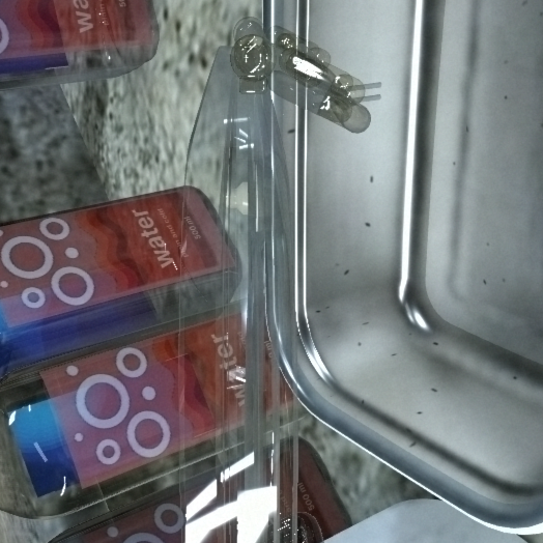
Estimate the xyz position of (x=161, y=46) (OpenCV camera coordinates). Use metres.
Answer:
(-0.054, -0.110, 0.418)

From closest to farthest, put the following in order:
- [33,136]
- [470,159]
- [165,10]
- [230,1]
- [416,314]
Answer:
[470,159]
[416,314]
[230,1]
[165,10]
[33,136]

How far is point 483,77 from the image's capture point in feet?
0.854

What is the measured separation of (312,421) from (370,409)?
0.123 meters

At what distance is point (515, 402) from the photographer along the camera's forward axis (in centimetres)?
26.2

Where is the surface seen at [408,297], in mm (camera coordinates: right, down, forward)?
(49, 10, 303)

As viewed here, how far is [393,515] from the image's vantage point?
1.061 ft

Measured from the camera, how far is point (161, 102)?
1.410 ft

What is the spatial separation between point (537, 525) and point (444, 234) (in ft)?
0.357

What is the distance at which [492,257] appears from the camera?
272 mm

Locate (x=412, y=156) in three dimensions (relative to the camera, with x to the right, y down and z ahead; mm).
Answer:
(47, -38, 286)

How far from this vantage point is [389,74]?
273 millimetres

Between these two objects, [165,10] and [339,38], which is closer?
[339,38]

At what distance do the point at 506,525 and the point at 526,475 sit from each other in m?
0.018

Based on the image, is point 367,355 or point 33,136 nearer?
point 367,355

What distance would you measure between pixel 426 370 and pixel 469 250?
42 mm

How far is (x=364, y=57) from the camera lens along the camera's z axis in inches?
10.45

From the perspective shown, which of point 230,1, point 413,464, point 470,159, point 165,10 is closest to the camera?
point 413,464

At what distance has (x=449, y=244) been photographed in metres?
0.285

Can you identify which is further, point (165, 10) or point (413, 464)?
point (165, 10)

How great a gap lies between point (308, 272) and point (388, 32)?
79 millimetres

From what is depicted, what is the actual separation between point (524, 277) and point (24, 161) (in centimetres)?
32.4

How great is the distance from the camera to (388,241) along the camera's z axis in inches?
11.60
